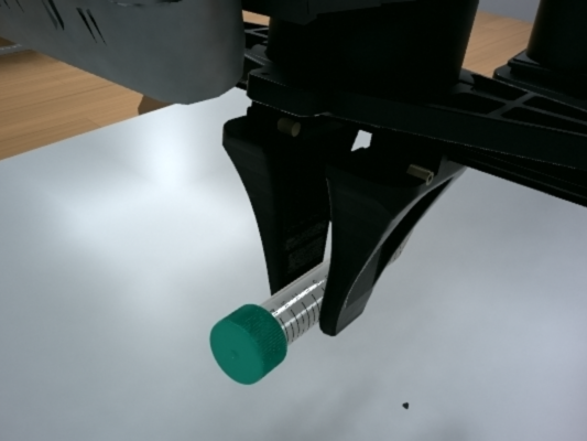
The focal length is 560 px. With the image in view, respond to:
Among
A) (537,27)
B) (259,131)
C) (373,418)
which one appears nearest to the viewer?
(259,131)

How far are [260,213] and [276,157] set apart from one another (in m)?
0.027

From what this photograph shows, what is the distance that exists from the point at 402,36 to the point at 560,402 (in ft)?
0.603

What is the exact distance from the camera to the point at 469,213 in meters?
0.367

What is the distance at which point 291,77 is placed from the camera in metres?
0.143

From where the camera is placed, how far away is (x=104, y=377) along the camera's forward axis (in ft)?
0.773

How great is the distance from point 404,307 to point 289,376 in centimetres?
7.6

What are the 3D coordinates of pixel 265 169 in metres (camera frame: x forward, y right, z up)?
(0.172, -0.008, 0.016)

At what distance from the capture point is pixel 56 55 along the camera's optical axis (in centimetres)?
12.1

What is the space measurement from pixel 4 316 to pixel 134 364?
0.233 ft

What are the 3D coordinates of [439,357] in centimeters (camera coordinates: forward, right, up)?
(26.0, 6.7, -6.3)

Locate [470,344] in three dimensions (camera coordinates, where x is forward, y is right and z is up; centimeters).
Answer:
(26.8, 8.4, -5.9)

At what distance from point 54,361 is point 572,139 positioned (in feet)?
0.708

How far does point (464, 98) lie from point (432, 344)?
0.148 m

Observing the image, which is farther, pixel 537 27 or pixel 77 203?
pixel 537 27

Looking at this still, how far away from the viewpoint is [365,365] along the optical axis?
0.252m

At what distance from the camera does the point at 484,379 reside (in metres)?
0.251

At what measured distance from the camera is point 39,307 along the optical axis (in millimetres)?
267

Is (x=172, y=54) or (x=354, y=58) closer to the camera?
(x=172, y=54)

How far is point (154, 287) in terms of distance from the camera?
285 mm

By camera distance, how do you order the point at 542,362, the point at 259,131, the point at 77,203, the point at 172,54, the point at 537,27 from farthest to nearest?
the point at 537,27 > the point at 77,203 > the point at 542,362 > the point at 259,131 > the point at 172,54

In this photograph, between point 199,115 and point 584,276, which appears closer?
point 584,276

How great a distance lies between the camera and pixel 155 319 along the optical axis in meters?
0.266
